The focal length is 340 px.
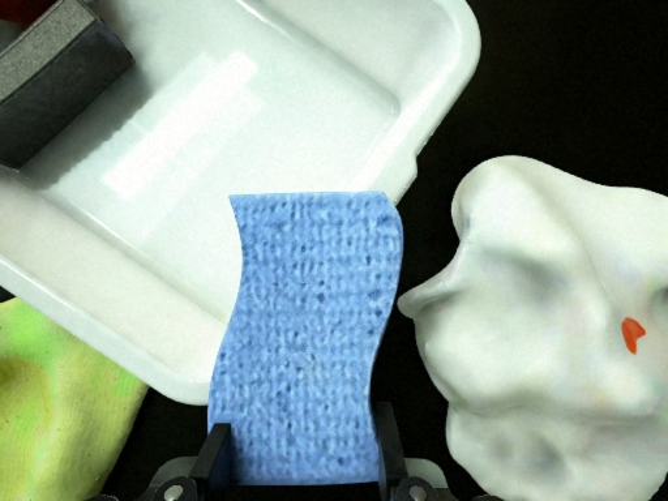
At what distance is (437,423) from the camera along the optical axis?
0.281 meters

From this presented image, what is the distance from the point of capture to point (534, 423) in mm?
216

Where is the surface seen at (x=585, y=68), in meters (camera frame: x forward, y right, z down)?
(0.302, 0.223, -0.162)

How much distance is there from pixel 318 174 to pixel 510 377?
0.645 feet

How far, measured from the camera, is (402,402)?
0.917ft

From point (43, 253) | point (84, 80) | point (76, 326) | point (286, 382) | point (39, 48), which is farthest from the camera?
point (84, 80)

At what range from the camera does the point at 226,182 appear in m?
0.273

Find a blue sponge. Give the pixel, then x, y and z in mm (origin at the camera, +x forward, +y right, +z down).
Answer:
(299, 324), at (130, -13, 28)

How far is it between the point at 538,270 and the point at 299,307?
5.69 inches

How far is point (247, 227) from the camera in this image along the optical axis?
5.10 inches

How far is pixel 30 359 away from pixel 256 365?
0.219 metres

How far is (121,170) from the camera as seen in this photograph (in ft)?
0.879

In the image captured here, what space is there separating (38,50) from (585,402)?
39.1 cm

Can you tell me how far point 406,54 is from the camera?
234mm

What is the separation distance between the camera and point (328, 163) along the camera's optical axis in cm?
27.9

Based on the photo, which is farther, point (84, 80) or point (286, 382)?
point (84, 80)

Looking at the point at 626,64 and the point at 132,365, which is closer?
the point at 132,365

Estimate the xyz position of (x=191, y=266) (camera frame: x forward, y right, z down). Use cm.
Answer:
(26.8, -11.3, 1.3)
